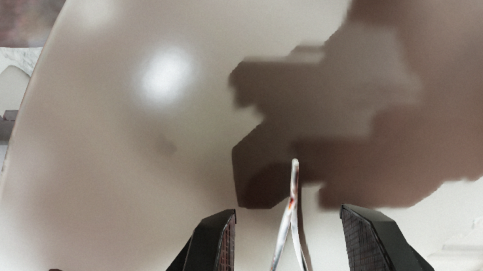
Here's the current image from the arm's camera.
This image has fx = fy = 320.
- Work out how far left or right the surface at (481, 263) is from the claw. Give it in cm. Digits only. Use signs: + is right.
= 10.8
- Operator question: is the surface at (189, 228) on the right of the gripper?
= No
- Along the approach axis, how far is the surface at (481, 263) ahead of the jaws? Give it in cm. Digits only.
= 1.2
